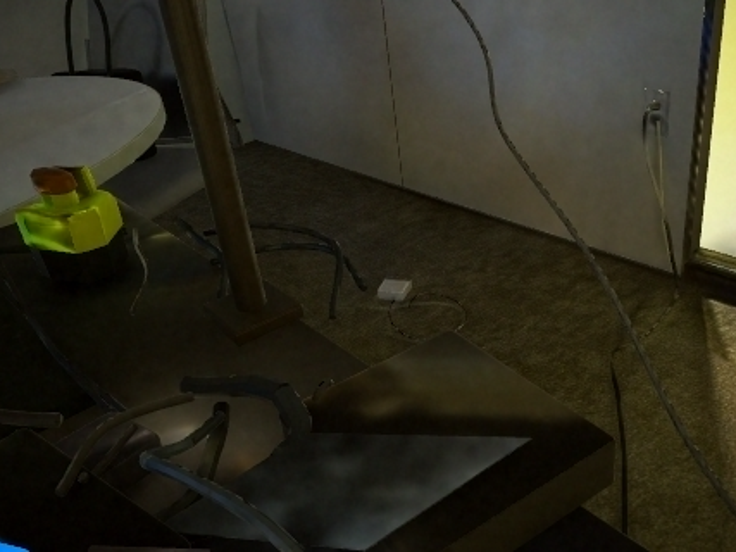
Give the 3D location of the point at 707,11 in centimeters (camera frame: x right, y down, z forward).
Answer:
(78.0, -60.8, 159.3)

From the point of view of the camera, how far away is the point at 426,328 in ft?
6.113

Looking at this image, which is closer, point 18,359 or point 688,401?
point 18,359

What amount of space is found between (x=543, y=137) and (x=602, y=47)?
34.2 cm

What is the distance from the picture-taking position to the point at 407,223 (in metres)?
2.484

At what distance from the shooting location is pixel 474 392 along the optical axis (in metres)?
0.371

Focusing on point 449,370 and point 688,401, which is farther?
point 688,401

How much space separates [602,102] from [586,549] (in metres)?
1.791

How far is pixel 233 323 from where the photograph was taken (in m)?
0.502

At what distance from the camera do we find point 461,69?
2286 mm

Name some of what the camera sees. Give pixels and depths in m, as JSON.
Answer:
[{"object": "flat rectangular panel", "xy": [476, 399], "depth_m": 0.366}, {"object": "white power adapter", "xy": [392, 287], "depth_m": 2.029}, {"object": "dark grey flat panel", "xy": [354, 480], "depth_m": 0.324}, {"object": "stop button", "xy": [54, 238], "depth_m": 0.598}]

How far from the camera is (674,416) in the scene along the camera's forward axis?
35.0 centimetres

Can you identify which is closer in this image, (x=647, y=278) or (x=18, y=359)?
(x=18, y=359)

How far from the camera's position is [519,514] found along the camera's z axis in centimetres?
30.5

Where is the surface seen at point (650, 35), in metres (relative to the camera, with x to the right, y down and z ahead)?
(0.701, -0.596, 1.722)

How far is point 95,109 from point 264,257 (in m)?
1.064

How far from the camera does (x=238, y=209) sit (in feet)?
1.580

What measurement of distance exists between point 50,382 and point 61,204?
0.675ft
